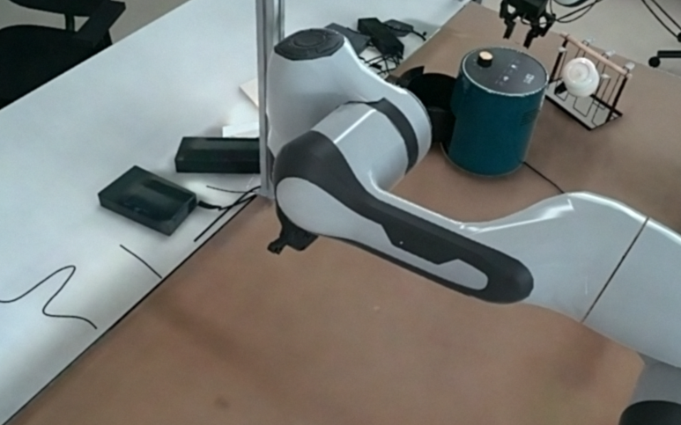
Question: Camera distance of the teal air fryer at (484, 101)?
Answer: 1.65 m.

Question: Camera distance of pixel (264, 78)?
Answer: 1.48 m.

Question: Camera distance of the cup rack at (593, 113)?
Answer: 2.04 m.

